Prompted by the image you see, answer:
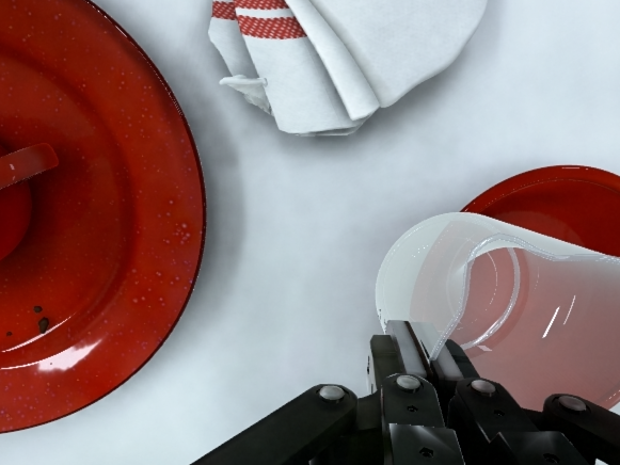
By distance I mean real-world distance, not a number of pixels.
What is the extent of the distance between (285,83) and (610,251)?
0.755 feet

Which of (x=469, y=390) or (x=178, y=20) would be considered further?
(x=178, y=20)

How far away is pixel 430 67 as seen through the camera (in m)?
0.264

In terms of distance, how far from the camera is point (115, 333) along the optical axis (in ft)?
0.974

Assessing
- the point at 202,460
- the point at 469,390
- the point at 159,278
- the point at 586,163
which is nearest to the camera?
the point at 202,460

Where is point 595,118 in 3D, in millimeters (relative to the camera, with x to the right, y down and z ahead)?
(185, -74, 338)

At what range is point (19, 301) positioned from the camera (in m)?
0.297

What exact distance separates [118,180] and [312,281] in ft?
0.436

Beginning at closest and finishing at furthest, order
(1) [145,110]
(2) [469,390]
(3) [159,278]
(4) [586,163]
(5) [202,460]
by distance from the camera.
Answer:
(5) [202,460] < (2) [469,390] < (1) [145,110] < (3) [159,278] < (4) [586,163]

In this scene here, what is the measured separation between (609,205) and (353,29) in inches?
7.16

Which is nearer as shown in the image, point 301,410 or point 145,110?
point 301,410

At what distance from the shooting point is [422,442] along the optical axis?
9.4 cm

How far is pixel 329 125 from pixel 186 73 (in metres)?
0.089

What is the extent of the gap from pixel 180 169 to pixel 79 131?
6.0 centimetres

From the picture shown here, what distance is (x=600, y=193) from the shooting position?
298 millimetres

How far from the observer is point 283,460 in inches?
3.78

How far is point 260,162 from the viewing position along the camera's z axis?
31.4 cm

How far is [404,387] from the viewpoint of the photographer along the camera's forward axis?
119 millimetres

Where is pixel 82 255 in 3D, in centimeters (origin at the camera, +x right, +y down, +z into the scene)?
(-13.0, 1.3, 29.6)

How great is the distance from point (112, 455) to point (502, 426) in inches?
12.40

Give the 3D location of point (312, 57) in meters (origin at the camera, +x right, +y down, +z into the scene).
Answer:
(0.001, -0.092, 0.271)

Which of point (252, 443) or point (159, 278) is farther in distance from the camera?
point (159, 278)

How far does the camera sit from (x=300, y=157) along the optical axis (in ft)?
1.037
